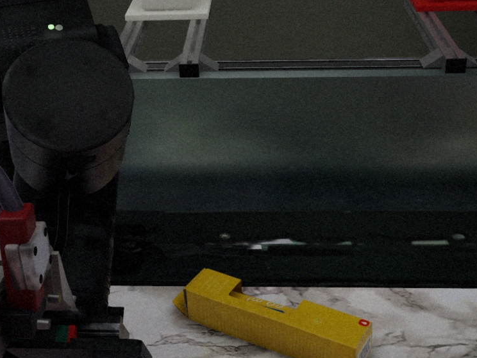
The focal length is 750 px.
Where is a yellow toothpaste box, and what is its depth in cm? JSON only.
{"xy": [320, 337], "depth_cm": 60.4}
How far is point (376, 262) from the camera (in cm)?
73.8
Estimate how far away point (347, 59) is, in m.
1.237
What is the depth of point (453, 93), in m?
1.097
